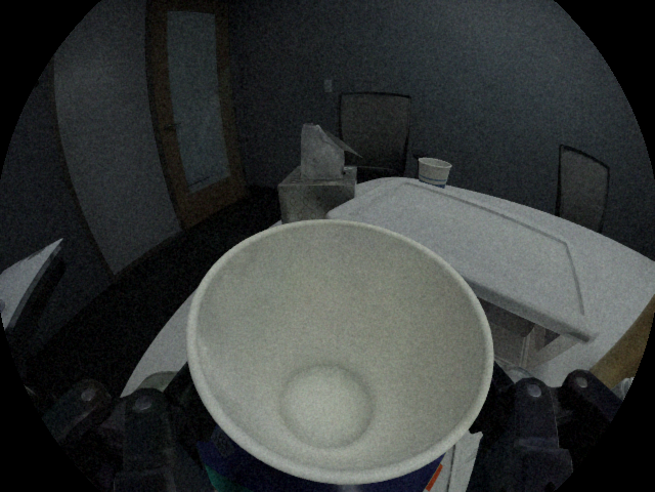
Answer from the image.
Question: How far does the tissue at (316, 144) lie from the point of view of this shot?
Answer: About 12.0 inches from the camera.

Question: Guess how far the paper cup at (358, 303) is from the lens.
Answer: Roughly 4.4 inches.

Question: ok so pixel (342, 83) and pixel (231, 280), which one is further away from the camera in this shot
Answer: My answer is pixel (342, 83).

